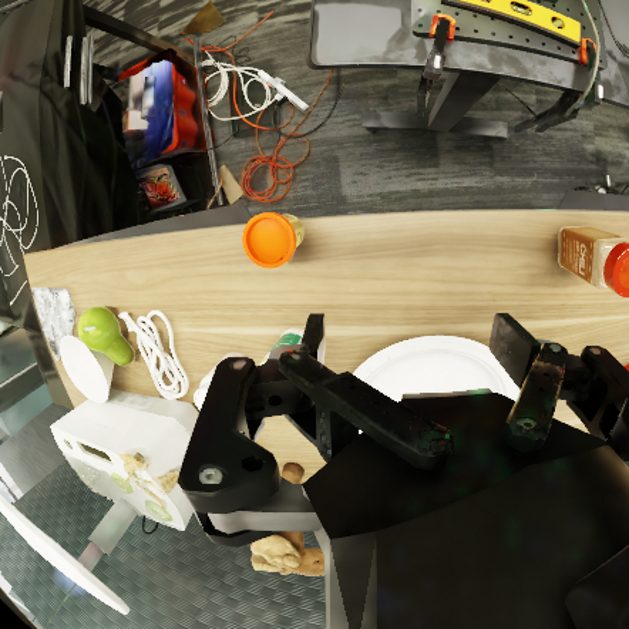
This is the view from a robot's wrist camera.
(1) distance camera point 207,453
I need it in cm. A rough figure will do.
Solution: Maybe 7 cm.
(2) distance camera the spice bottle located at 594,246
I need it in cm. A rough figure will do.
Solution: Maybe 20 cm.
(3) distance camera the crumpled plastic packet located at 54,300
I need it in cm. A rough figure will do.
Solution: Maybe 46 cm.
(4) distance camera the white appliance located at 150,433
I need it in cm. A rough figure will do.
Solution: Maybe 39 cm.
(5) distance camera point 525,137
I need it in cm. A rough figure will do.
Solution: Maybe 102 cm.
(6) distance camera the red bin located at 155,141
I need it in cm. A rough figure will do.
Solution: Maybe 103 cm.
